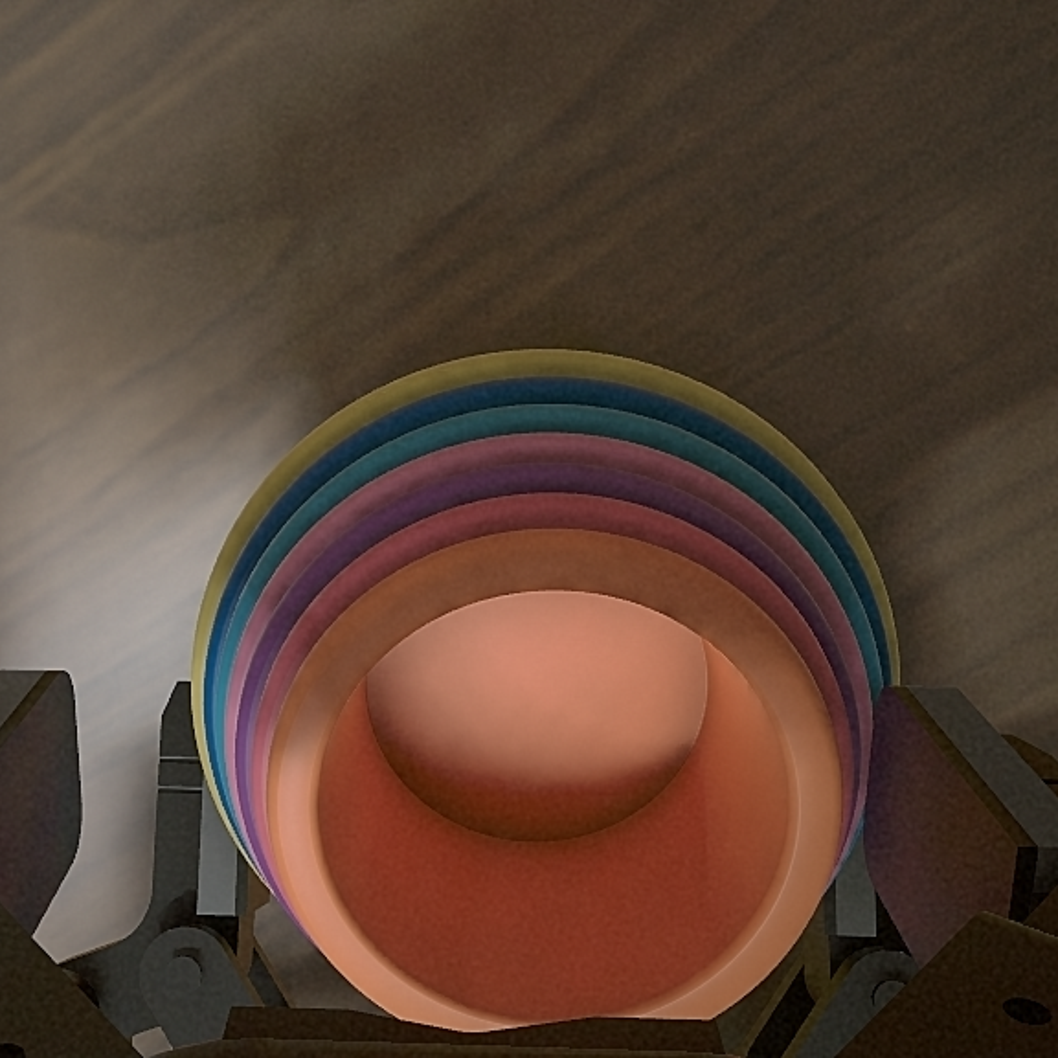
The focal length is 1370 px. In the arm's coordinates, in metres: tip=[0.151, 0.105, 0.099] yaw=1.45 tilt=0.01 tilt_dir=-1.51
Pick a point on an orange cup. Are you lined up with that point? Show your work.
Orange cup: at (421, 757)
Going straight down, the gripper lands at: (469, 667)
Error right in the picture: about -0.006 m
Error up in the picture: about -0.013 m
Picture right, in the arm's axes = (cos(yaw), sin(yaw)) = (cos(1.45), sin(1.45)) = (0.121, 0.993)
Picture up, in the arm's axes = (-sin(yaw), cos(yaw)) = (-0.993, 0.121)
Move = error right * picture right + error up * picture up = -0.006 * (0.121, 0.993) + (-0.013) * (-0.993, 0.121) = (0.012, -0.008) m
Goal = tip + move = (0.151, 0.105) + (0.012, -0.008) = (0.163, 0.097) m
Distance to move = sqrt(0.012^2 + (-0.008)^2) = 0.014 m
Lined up (within 0.02 m)? 0.014 < 0.02, so yes
